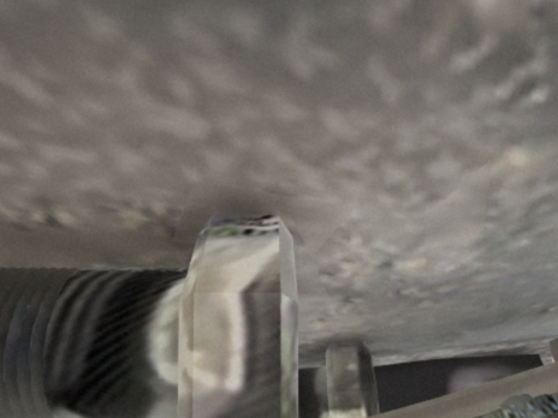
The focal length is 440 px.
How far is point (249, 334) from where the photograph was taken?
10.7cm

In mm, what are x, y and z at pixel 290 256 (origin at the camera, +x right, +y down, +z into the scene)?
(3, 14, 129)

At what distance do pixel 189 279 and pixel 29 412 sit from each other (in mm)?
56

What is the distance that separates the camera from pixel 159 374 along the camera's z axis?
4.64 inches

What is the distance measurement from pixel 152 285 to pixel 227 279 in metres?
0.029

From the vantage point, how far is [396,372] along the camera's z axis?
0.353m

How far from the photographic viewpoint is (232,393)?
10.6cm

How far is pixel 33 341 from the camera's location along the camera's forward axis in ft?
0.388

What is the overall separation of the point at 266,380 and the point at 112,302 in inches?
1.90

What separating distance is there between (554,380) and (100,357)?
0.216 metres

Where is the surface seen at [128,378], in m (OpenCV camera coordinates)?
(-0.039, 0.044, 0.118)

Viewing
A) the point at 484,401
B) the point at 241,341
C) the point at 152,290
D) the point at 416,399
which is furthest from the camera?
the point at 416,399

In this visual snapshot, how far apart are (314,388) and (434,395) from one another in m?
0.130

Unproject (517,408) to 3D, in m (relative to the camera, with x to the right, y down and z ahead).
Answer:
(0.111, 0.093, 0.202)

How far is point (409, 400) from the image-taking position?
1.119 feet

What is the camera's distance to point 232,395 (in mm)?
106

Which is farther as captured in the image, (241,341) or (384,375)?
(384,375)

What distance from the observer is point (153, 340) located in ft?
0.390

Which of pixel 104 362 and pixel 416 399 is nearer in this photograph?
pixel 104 362

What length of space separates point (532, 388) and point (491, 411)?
3.0cm

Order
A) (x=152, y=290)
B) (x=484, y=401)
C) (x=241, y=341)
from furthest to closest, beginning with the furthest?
(x=484, y=401), (x=152, y=290), (x=241, y=341)

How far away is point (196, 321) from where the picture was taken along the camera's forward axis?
0.107 m

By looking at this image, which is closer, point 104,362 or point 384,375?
point 104,362
